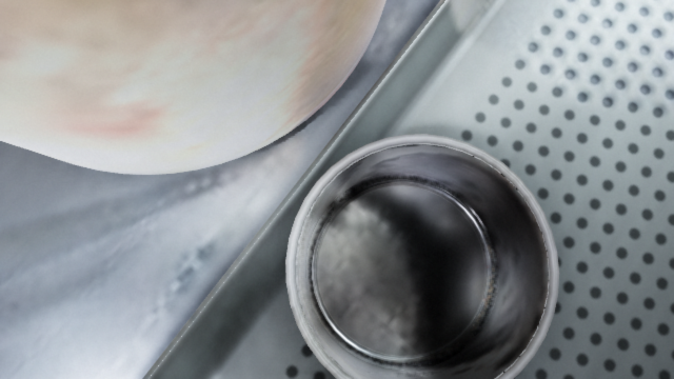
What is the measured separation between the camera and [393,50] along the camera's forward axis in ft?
0.380

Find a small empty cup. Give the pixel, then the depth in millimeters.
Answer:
(411, 236), 105 millimeters

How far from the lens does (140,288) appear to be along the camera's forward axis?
10.6 cm

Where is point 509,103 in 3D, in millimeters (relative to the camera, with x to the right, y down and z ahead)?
(37, -18, 112)

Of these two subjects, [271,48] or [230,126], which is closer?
[271,48]

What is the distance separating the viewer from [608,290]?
0.106 metres

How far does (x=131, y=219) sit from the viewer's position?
10.8 centimetres

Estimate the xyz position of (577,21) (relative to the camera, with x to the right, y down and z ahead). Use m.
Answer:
(0.053, -0.037, 0.115)

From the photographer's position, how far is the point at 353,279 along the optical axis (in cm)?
10.4

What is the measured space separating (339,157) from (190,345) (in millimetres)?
44

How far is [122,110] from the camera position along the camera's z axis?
0.060 metres

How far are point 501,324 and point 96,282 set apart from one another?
0.079 meters

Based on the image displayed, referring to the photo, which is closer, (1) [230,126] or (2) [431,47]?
(1) [230,126]

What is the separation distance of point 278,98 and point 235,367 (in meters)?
0.054

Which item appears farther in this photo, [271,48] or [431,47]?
[431,47]

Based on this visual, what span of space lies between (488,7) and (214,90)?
0.075m

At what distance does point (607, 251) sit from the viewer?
0.107 metres

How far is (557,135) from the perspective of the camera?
0.363 feet
